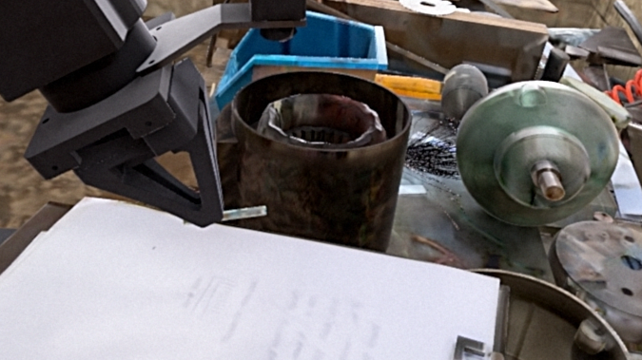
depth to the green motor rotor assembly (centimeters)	54.8
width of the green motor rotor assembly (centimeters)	15.4
